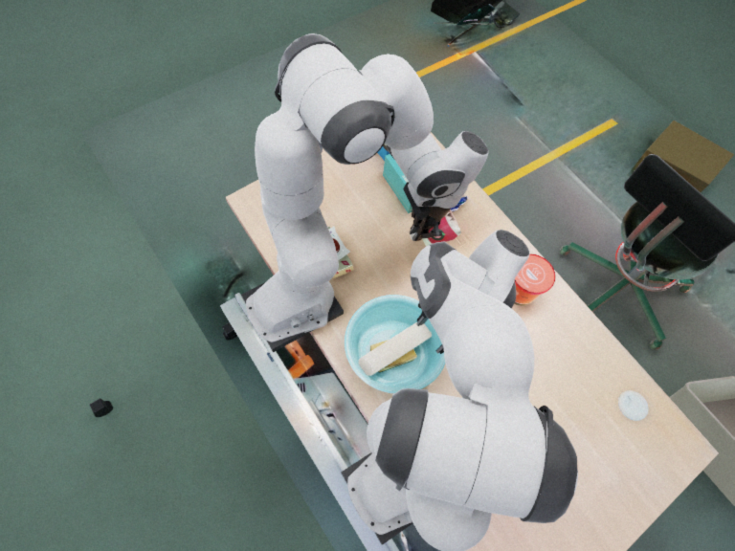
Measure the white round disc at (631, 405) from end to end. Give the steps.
Physical span ≈ 7.5 cm
Endpoints: (618, 405), (647, 405)
Apparent span = 647 - 618 = 29 px
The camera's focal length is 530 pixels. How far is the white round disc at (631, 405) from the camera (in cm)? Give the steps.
Depth = focal length * physical span / apparent span = 530 * 7.5 / 29 = 137.1 cm
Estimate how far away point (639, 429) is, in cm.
128.6
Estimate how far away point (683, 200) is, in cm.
135.2
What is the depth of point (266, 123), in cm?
80.9
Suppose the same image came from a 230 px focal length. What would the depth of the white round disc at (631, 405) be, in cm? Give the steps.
Depth = focal length * physical span / apparent span = 230 * 7.5 / 29 = 59.5 cm
